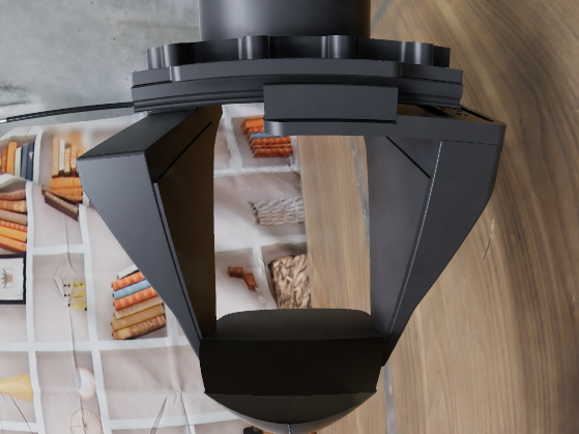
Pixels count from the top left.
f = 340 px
Can you tell if the spot at x=174, y=369 is more than 40 centimetres away from the camera? Answer yes or no.
Yes.

Can you tell if the spot at x=169, y=228 is more than 20 centimetres away from the camera? Answer yes or no.
No.

Can you tell if the black computer mouse located at x=330, y=374 is more than 17 centimetres away from the camera? Answer yes or no.
No.

Can you tell if the spot at x=373, y=201 is more than 20 centimetres away from the camera? Answer yes or no.
No.

